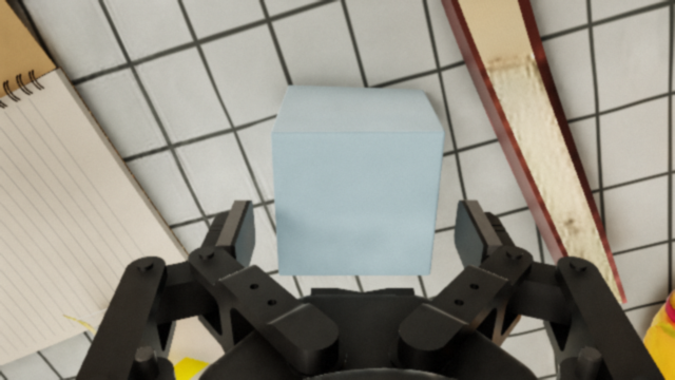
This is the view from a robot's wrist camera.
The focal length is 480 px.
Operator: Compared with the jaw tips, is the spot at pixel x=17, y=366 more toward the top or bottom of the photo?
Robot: Bottom.
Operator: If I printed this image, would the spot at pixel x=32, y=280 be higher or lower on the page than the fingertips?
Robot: Lower.
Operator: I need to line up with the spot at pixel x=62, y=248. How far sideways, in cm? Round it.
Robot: Left by 17 centimeters.
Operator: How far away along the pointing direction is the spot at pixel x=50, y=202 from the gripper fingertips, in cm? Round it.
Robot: 6 centimeters.
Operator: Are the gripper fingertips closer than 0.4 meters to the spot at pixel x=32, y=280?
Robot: Yep.
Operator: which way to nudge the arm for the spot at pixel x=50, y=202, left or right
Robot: Left.
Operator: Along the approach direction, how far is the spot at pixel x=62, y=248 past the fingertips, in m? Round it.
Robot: 0.06 meters.
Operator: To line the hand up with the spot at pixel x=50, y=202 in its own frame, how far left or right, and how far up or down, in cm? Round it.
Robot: Left by 17 centimeters and down by 3 centimeters.
